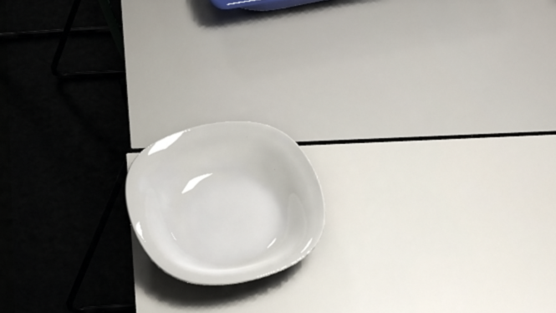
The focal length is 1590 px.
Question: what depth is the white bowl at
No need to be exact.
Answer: Approximately 1.7 meters.

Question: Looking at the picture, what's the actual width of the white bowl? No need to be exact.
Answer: Approximately 0.2 meters.

